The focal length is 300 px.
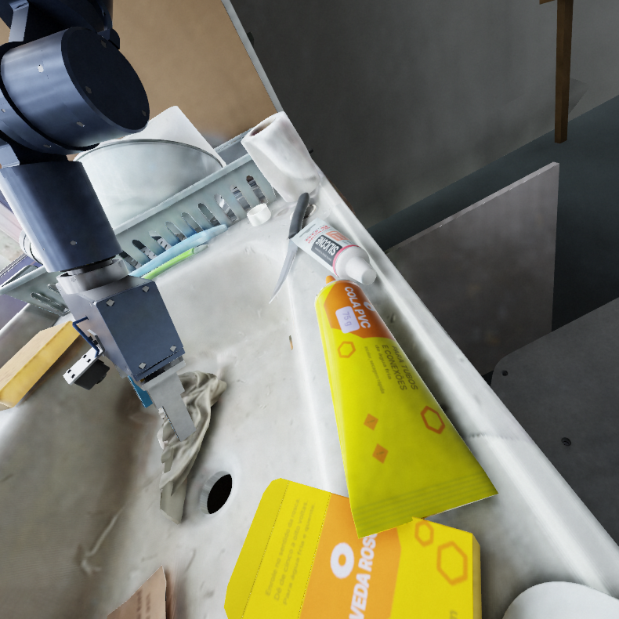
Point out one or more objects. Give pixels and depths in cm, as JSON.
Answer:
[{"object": "white hollow cylinder", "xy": [289, 168], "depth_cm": 38.5}, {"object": "yellow glue tube", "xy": [403, 449], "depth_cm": 12.4}, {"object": "yellow sponge", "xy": [21, 376], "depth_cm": 39.7}, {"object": "white flat ring", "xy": [544, 614], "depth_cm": 9.1}]

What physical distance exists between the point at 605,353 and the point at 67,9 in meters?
0.831

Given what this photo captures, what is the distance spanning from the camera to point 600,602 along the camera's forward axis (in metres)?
0.084

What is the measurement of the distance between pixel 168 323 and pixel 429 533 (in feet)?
0.806

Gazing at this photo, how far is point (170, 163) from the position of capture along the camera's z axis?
1.388 ft

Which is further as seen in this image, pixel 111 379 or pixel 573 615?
pixel 111 379

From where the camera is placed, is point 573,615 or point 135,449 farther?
point 135,449

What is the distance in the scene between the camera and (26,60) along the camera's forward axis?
191 millimetres

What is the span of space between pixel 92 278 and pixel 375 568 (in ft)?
0.973

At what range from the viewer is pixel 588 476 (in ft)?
1.394

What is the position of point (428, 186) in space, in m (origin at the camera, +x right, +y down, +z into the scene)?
(0.806, -0.834, 1.808)

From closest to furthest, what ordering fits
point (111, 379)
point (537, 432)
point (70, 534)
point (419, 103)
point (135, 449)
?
1. point (70, 534)
2. point (135, 449)
3. point (111, 379)
4. point (537, 432)
5. point (419, 103)

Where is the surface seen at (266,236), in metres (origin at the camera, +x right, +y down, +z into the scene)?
(-0.057, -0.107, 0.410)

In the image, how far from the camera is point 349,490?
117 millimetres

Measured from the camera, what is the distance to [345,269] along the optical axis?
0.227m

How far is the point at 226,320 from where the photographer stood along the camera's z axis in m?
0.462

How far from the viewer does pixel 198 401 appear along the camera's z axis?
1.305 ft

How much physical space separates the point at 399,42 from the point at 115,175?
164.6cm
